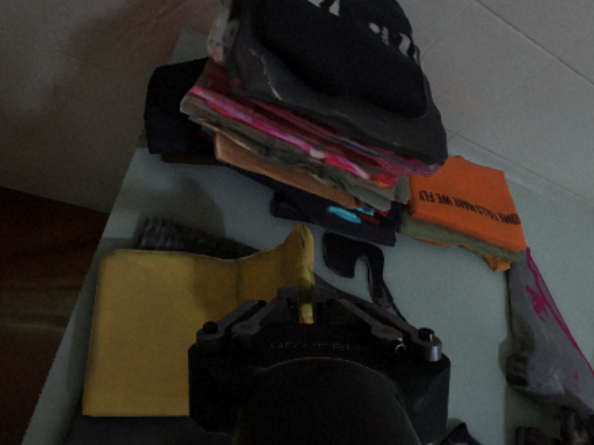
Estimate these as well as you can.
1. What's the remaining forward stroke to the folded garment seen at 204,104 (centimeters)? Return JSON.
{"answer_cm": 10.4}
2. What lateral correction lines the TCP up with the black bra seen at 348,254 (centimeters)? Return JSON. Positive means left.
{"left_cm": -7.1}
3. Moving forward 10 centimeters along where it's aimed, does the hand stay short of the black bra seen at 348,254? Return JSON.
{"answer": true}
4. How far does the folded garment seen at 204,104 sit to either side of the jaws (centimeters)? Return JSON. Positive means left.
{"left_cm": 9.6}
